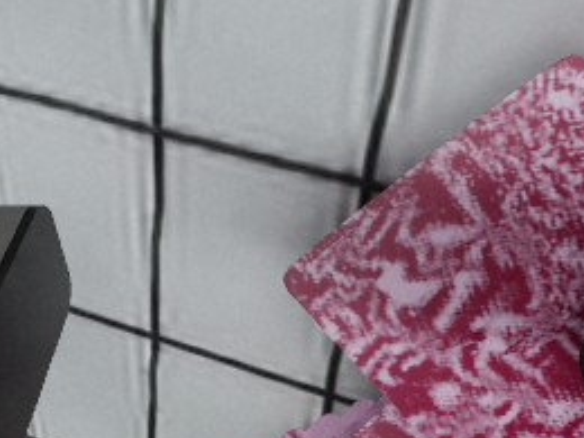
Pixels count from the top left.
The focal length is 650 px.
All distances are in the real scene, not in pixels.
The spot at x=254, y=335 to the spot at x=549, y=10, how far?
About 80 millimeters
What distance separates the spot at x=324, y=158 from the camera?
About 108 millimeters
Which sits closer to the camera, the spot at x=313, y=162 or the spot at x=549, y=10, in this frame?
The spot at x=549, y=10
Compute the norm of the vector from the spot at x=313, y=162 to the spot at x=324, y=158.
About 2 millimeters
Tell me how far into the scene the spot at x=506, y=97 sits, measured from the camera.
About 90 millimeters
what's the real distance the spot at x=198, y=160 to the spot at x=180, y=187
About 7 millimeters
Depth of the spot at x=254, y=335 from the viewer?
About 131 millimeters
